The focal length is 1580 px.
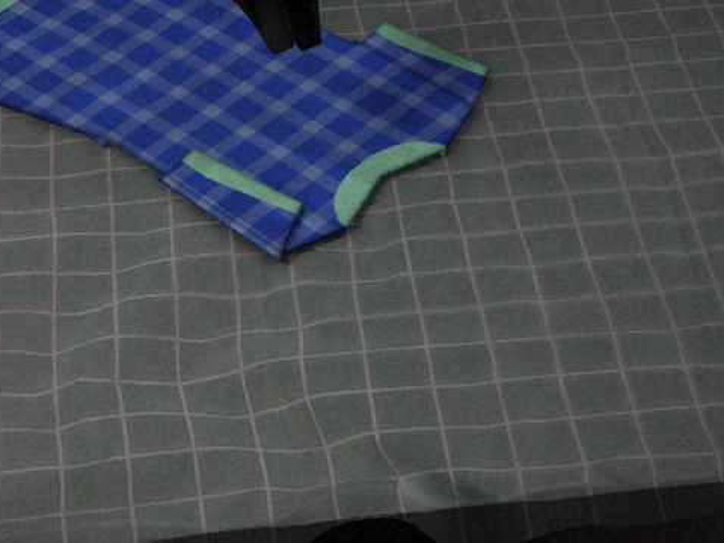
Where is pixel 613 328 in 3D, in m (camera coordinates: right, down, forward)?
(0.192, 0.043, 1.209)

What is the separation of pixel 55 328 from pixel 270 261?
0.18 m

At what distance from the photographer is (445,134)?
135.5cm

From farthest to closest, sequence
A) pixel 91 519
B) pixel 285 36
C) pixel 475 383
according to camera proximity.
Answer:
pixel 285 36 > pixel 475 383 > pixel 91 519

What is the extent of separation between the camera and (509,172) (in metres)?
1.33

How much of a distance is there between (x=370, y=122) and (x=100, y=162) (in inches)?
9.21

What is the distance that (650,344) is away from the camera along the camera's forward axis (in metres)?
1.20

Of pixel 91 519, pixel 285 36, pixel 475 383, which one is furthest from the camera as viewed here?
pixel 285 36

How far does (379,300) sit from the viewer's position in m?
1.23

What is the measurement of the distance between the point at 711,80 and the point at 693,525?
2.490 ft

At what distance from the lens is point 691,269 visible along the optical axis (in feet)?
4.11

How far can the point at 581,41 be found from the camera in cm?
145.4

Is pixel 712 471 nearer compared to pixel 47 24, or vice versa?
pixel 712 471

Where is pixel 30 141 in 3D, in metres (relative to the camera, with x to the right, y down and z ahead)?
(-0.285, -0.112, 1.354)

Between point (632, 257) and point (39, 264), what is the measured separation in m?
0.47

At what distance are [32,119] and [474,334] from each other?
0.45 metres

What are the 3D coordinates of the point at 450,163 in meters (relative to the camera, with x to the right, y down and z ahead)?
(0.075, -0.091, 1.337)

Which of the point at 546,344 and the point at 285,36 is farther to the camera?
the point at 285,36

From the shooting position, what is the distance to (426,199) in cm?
130.6

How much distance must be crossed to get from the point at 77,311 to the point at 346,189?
0.25 metres

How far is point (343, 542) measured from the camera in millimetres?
1965

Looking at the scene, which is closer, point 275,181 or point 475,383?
point 475,383

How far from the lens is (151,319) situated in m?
1.21
